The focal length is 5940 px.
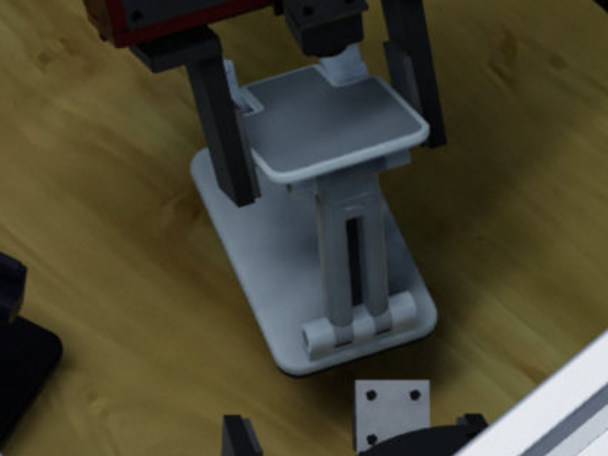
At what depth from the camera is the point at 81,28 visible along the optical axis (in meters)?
2.426

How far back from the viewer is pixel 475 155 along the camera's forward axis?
2.394 metres

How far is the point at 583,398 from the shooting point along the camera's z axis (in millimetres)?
1340

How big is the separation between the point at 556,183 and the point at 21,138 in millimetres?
217

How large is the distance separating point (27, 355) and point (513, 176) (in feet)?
0.695

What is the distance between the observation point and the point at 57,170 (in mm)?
2393

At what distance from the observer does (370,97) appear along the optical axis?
2.246 meters

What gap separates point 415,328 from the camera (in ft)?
7.506

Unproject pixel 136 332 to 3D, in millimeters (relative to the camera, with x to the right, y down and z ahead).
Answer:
(-66, 41, 2355)

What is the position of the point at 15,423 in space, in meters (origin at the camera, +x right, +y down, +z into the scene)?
(-0.113, 0.076, 2.328)

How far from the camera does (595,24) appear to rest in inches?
95.45

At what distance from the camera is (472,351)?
2349mm

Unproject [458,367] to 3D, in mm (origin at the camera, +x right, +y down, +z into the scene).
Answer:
(61, 55, 2346)

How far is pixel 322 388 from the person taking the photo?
7.683 ft
